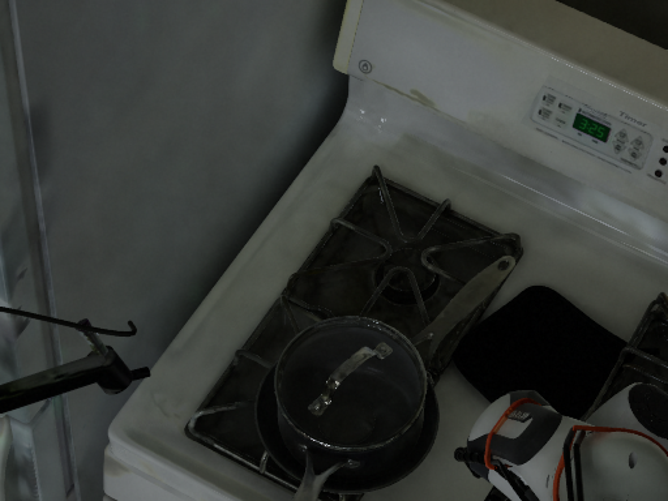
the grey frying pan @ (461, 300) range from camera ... 2.60 m.
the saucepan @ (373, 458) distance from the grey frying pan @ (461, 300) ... 0.24 m.
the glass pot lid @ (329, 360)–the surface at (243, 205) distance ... 0.35 m.
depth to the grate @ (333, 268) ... 2.71 m.
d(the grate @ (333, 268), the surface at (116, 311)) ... 0.29 m.
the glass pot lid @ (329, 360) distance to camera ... 2.50 m.
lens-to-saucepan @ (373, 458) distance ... 2.47 m.
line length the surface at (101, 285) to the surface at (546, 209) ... 0.62 m.
